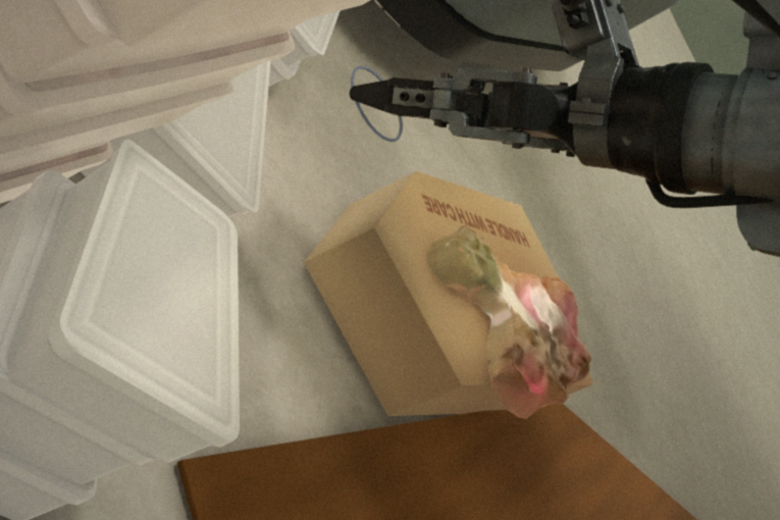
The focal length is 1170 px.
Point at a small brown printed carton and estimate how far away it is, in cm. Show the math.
Position in the image: (412, 327)
Edge pixels: (386, 186), (487, 370)
Apparent size = sqrt((487 - 386)^2 + (370 - 186)^2) = 210 px
Physical size: about 15.4 cm
Distance from the camera = focal length * physical size / apparent size = 1170 * 15.4 / 210 = 85.8 cm
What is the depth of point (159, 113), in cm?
51.5
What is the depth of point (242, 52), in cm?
50.9
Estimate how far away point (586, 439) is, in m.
1.070
